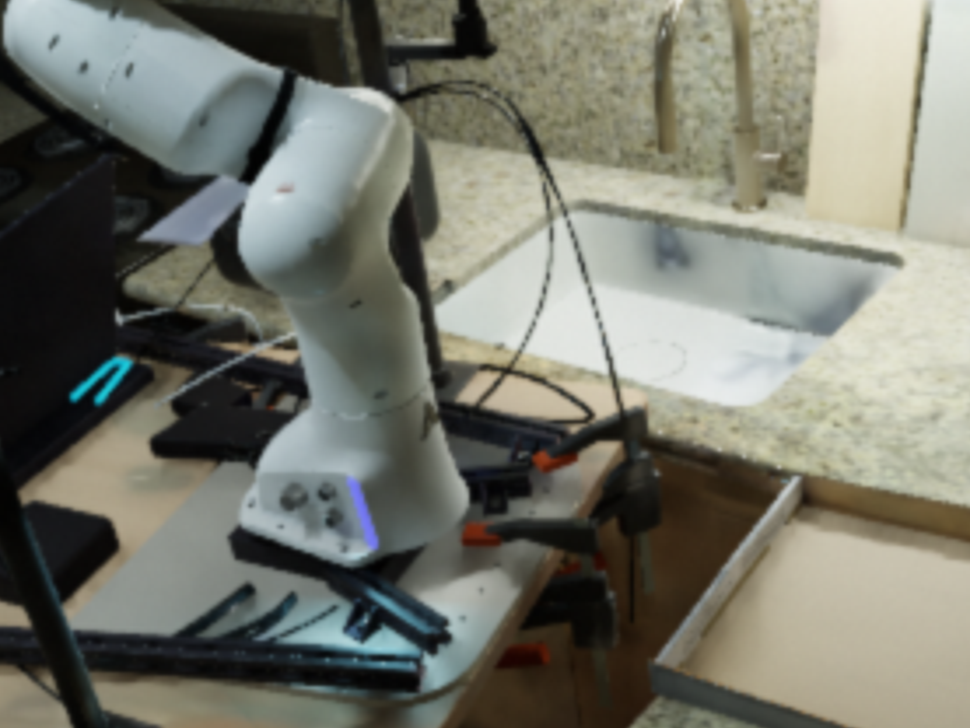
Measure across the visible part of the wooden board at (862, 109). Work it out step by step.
Actual span ≈ 13.3 cm
Opposite edges: (813, 106), (913, 113)
Span in pixels = √((913 − 813)² + (113 − 106)²) = 100 px
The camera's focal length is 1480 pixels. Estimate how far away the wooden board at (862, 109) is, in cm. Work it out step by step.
Depth = focal length × actual span / span in pixels = 1480 × 13.3 / 100 = 196.8 cm
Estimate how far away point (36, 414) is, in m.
1.770
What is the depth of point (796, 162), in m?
2.115
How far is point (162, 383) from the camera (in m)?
1.849
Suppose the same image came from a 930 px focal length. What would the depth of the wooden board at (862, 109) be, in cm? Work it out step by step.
Depth = focal length × actual span / span in pixels = 930 × 13.3 / 100 = 123.7 cm
